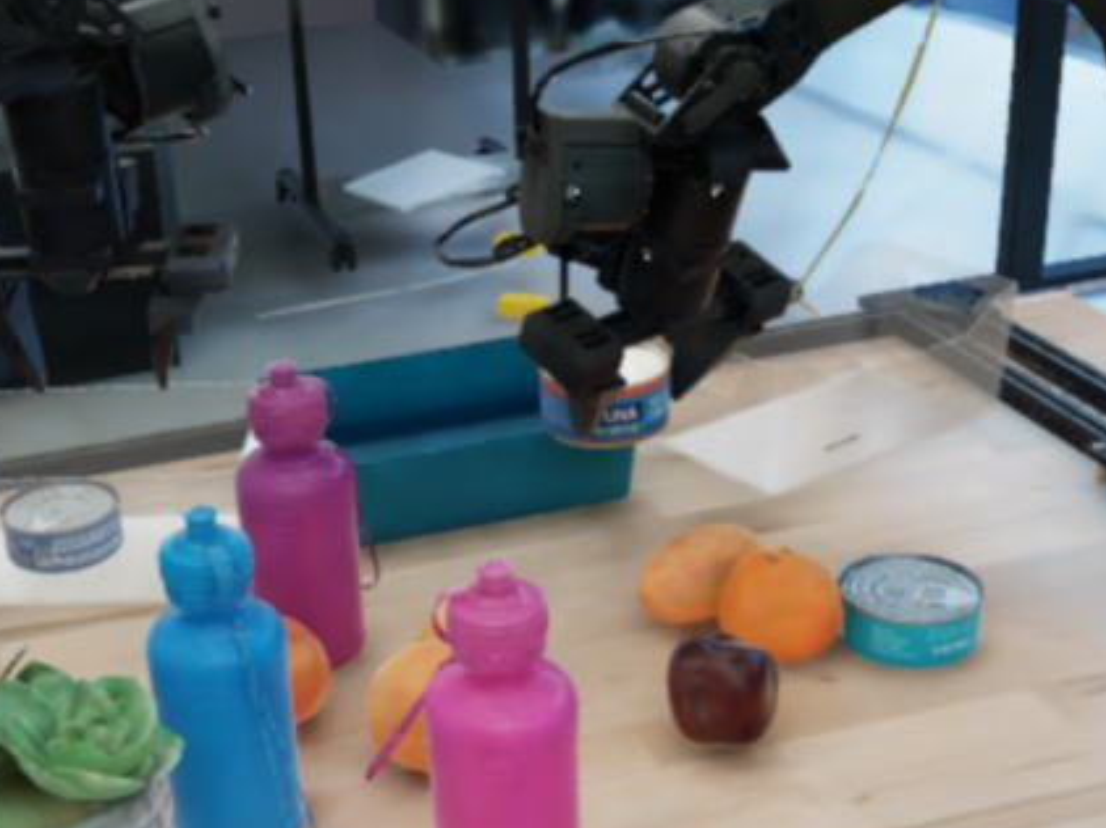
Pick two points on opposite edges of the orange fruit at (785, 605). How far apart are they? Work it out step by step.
Physical size ~ 7.1 cm
Opposite edges: (728, 577), (837, 631)
Size in pixels = sqrt((837 - 728)**2 + (631 - 577)**2) = 122 px
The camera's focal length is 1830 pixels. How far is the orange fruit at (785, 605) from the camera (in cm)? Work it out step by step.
Depth = focal length * physical size / size in pixels = 1830 * 7.1 / 122 = 106.5 cm
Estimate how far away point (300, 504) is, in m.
1.08
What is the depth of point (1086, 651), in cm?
109.0
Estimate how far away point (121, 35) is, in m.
0.99
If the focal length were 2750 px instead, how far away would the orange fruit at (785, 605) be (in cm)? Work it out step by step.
Depth = focal length * physical size / size in pixels = 2750 * 7.1 / 122 = 160.0 cm
